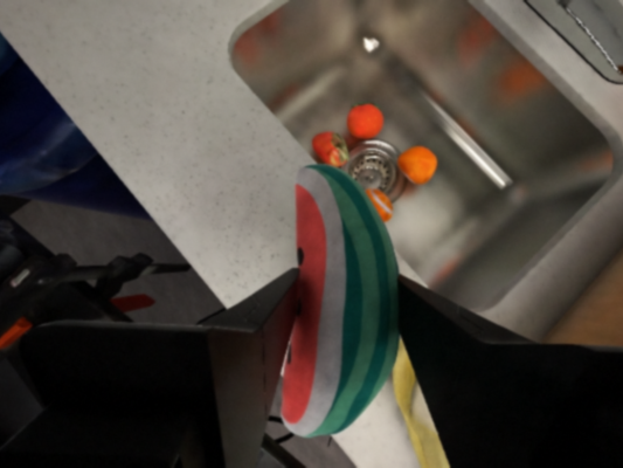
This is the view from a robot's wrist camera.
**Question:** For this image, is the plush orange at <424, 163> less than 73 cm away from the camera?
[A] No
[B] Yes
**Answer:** B

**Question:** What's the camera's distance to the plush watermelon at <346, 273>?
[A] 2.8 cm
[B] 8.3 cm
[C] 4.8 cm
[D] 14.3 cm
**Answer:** B

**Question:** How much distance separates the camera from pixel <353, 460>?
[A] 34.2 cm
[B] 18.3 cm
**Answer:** B

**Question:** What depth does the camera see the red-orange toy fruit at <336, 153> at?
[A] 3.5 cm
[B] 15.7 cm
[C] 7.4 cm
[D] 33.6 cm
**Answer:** D

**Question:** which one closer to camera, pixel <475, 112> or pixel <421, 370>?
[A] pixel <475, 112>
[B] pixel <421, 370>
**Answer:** B

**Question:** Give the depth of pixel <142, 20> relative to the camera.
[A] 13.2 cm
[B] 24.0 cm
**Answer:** B

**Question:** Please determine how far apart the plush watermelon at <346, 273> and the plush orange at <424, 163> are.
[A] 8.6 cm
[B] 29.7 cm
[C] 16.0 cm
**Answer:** B

